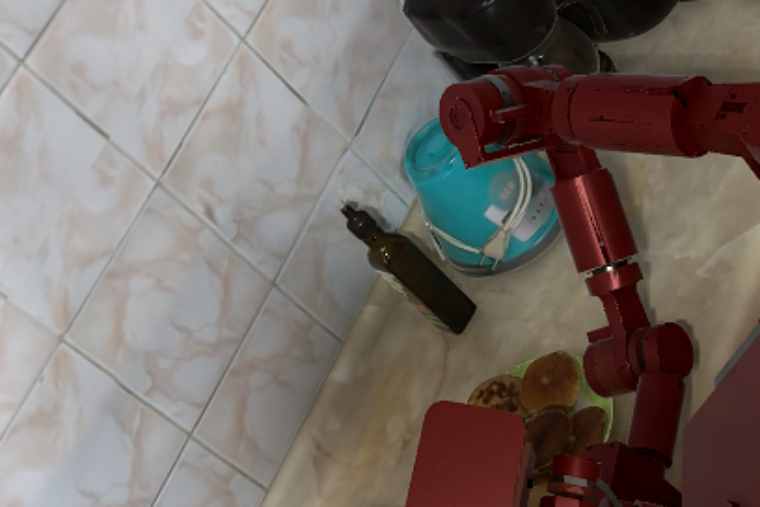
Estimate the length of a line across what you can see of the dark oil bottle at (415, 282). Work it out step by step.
True size ~ 5.7 cm
Edges: (402, 296), (435, 263)
Apparent size = sqrt((435 - 402)**2 + (296 - 263)**2) = 47 px
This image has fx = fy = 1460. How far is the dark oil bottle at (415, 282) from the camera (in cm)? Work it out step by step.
Depth = focal length * true size / apparent size = 1460 * 5.7 / 47 = 177.1 cm
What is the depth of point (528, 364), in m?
1.651
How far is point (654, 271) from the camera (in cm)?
166.0
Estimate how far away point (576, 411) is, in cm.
159.0
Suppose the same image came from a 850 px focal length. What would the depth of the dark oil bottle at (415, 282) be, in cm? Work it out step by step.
Depth = focal length * true size / apparent size = 850 * 5.7 / 47 = 103.1 cm
